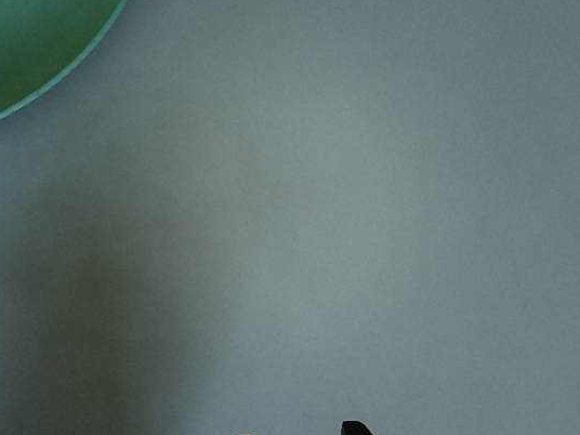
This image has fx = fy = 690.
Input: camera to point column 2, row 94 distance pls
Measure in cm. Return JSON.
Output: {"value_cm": 21.0}
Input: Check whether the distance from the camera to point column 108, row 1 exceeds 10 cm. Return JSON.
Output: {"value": true}
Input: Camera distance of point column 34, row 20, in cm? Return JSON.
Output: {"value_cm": 22.5}
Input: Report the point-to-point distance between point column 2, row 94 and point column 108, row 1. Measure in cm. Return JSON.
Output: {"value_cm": 4.4}
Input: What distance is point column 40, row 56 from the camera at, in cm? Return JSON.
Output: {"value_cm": 21.7}
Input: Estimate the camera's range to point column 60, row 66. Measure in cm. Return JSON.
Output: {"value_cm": 21.0}
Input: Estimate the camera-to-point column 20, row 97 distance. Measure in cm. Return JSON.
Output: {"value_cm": 20.6}
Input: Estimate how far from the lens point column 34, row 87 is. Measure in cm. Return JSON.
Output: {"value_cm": 20.8}
